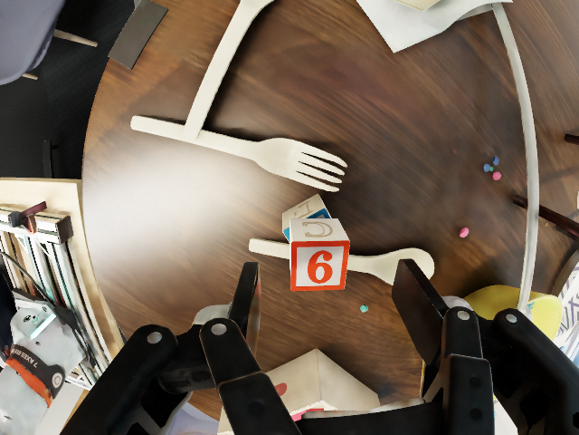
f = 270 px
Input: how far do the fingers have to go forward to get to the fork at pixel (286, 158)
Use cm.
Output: Roughly 7.2 centimetres.
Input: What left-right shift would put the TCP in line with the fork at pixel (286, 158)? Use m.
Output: Left 0.020 metres.
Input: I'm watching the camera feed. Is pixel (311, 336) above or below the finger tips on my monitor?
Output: Below.
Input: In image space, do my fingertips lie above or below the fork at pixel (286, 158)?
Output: Below.
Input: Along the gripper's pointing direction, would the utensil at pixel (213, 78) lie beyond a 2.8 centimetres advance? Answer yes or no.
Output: Yes.
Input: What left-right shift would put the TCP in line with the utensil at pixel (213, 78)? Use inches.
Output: Left 2.5 inches.
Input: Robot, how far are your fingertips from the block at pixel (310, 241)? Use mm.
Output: Roughly 18 millimetres.
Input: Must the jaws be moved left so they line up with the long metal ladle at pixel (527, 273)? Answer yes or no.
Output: No.
